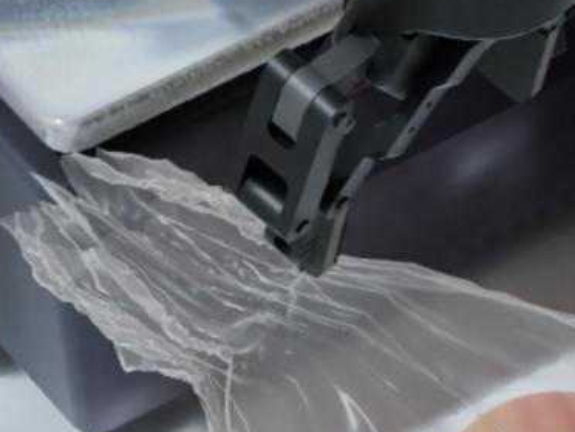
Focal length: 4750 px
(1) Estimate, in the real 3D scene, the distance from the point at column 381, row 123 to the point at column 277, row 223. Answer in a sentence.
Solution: Measured in 3D, the distance from the point at column 381, row 123 to the point at column 277, row 223 is 0.04 m.
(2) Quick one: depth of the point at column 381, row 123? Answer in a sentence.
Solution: Looking through the camera, the point at column 381, row 123 is about 1.34 m away.
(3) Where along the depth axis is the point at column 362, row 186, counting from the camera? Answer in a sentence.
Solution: The camera's distance to the point at column 362, row 186 comes out to 1.62 m.
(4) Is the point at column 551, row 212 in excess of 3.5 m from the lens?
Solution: nope
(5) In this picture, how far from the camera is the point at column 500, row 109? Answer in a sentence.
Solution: The z-distance from the camera to the point at column 500, row 109 is 1.64 m.
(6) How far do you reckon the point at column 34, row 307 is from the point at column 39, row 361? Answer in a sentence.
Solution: The point at column 39, row 361 lies at a distance from the point at column 34, row 307 of about 0.03 m.
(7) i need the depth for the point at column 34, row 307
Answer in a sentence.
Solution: The camera sees the point at column 34, row 307 at a depth of 1.60 m.
